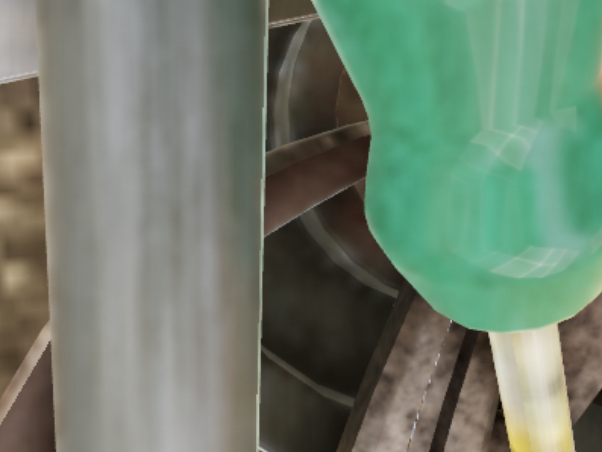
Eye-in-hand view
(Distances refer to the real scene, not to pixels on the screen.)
- line length the point at <217, 31> to the point at <398, 304>: 54 millimeters
- depth of the point at <316, 396>: 157 millimeters
- the point at <398, 304> distance from lens: 139 millimeters
- measured depth of the point at <105, 99>: 98 millimeters
- line length the point at <388, 122> to the point at <446, 255>: 15 millimeters
